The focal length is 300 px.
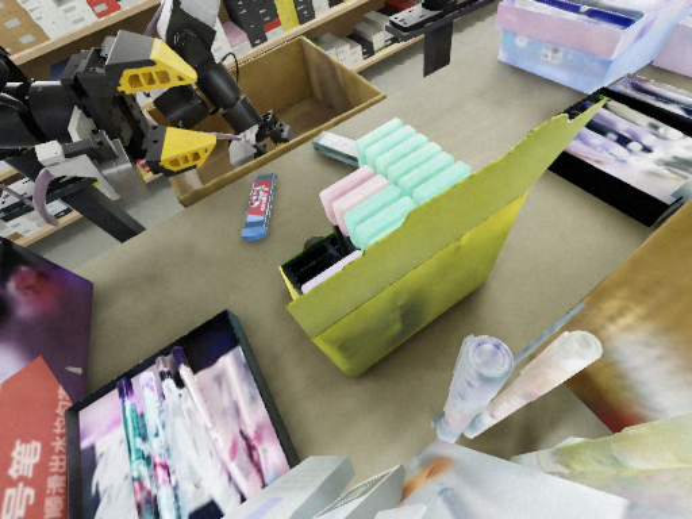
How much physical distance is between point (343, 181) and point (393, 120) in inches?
3.02

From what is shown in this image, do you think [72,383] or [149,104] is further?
[149,104]

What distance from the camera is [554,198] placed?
329 millimetres

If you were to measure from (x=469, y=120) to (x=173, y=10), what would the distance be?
1.379 ft

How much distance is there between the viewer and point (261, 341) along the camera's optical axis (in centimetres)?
30.7

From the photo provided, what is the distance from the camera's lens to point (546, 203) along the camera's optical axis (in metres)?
0.328

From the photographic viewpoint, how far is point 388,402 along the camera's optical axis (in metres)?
0.254

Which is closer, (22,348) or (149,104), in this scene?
(22,348)

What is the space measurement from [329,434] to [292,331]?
99 millimetres

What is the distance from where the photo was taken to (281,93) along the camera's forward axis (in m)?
0.746

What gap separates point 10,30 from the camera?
1.172 meters

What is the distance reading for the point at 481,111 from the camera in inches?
16.91

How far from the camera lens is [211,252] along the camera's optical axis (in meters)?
0.387

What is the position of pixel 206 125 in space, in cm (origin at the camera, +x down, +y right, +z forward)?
(-31.4, -32.7, 70.6)

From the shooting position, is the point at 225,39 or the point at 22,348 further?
the point at 225,39

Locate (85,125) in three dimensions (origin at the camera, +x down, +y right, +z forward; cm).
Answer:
(-12.2, -23.6, 27.4)

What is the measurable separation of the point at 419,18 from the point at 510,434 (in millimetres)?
703
